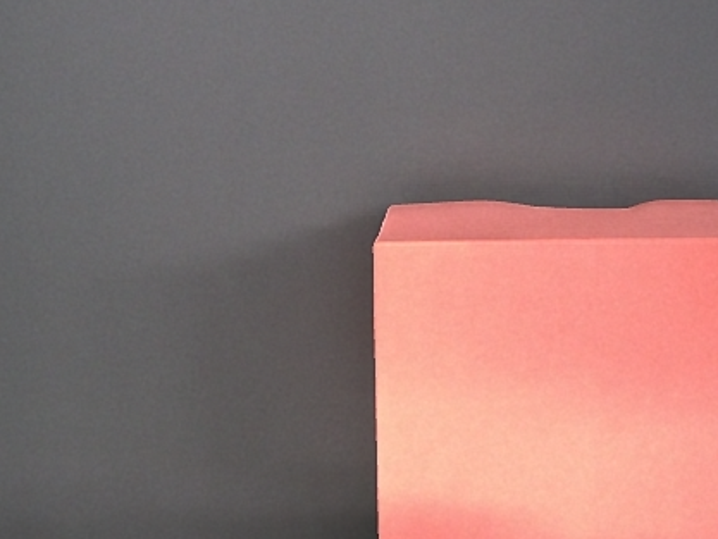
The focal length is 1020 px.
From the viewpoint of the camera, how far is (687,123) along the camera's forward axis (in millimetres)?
187

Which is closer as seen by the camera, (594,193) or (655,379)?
(655,379)

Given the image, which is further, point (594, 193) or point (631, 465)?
point (594, 193)

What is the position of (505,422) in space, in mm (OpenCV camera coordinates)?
(20, 21, 141)

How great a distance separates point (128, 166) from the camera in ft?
0.64

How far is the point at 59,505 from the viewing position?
0.21 metres

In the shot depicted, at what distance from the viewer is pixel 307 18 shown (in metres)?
0.19

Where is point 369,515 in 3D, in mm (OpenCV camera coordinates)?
(2, 49, 202)

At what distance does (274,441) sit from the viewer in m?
0.20

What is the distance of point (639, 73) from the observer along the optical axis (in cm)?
18.6

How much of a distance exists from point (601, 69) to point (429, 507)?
0.293ft

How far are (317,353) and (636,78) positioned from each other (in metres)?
0.08

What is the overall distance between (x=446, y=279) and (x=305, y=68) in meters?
0.07

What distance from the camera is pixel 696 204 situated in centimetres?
17.9

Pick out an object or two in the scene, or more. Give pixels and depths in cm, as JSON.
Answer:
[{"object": "coral block", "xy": [613, 383], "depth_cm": 13.9}]

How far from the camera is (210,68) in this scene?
192 millimetres
